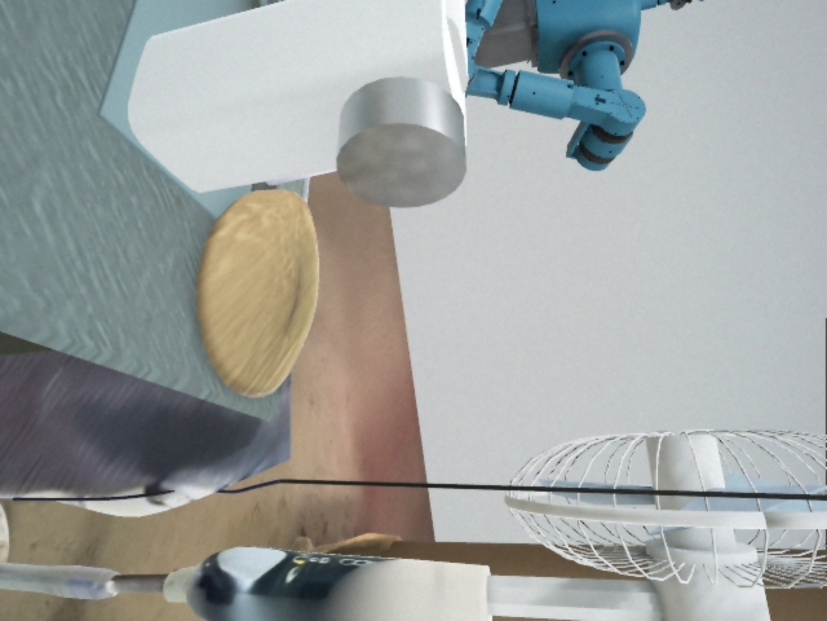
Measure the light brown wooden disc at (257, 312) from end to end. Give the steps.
Physical size ≈ 20.9 cm
Edge pixels: (257, 190), (257, 397)
Size in pixels = 397 - 190 = 207 px
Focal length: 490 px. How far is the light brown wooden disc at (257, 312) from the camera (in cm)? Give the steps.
Distance from the camera = focal length × physical size / size in pixels = 490 × 20.9 / 207 = 49.5 cm
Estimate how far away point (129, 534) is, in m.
1.322
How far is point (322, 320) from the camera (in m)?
2.656
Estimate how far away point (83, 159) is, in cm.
32.9
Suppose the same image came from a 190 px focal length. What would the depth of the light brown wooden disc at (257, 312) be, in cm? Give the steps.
Distance from the camera = focal length × physical size / size in pixels = 190 × 20.9 / 207 = 19.2 cm
